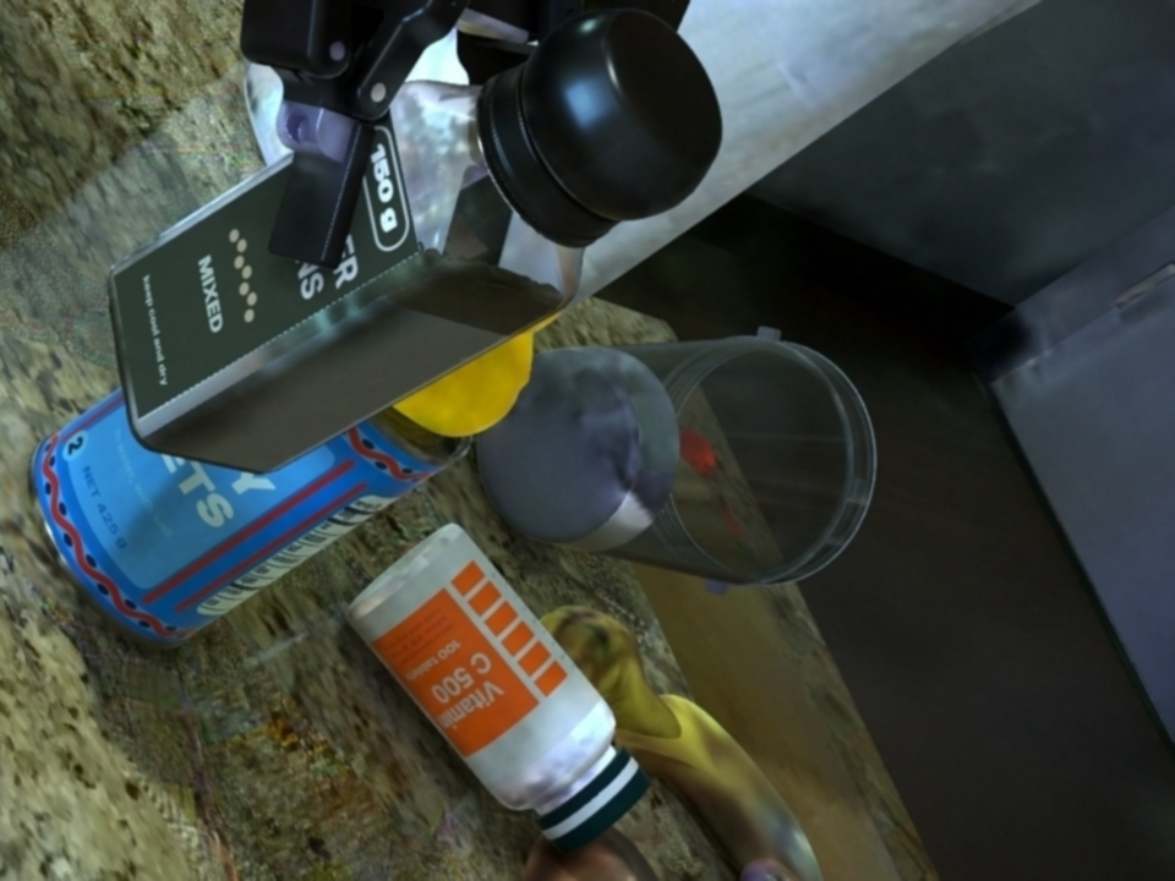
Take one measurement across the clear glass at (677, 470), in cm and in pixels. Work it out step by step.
Physical span: about 9.4 cm
Edges: (664, 342), (689, 574)
Span in the image = sqrt((689 - 664)^2 + (574 - 342)^2) = 233 px
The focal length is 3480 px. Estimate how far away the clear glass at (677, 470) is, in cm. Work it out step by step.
Distance from the camera = focal length * physical span / span in the image = 3480 * 9.4 / 233 = 140.4 cm
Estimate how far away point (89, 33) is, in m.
1.25
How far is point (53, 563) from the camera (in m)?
1.03
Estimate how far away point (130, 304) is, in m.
0.92
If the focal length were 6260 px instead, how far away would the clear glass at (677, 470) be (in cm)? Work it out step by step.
Distance from the camera = focal length * physical span / span in the image = 6260 * 9.4 / 233 = 252.5 cm
